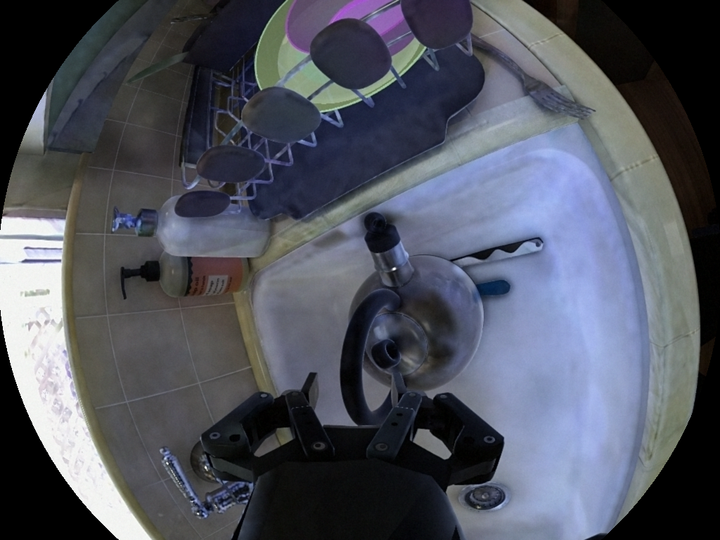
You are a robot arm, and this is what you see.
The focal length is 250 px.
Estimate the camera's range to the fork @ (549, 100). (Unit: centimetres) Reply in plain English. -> From where the picture was taken, the fork @ (549, 100) is about 13.9 centimetres away.
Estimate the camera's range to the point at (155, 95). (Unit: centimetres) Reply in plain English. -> From where the picture was taken, the point at (155, 95) is about 28.8 centimetres away.
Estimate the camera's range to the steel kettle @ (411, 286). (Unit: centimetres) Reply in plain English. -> From where the picture was taken, the steel kettle @ (411, 286) is about 27.0 centimetres away.
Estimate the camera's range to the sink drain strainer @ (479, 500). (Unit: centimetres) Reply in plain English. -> From where the picture was taken, the sink drain strainer @ (479, 500) is about 33.5 centimetres away.
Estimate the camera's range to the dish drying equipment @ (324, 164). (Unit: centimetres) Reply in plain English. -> From where the picture was taken, the dish drying equipment @ (324, 164) is about 24.1 centimetres away.
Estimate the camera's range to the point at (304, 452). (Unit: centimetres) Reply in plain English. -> From where the picture was taken, the point at (304, 452) is about 8.6 centimetres away.
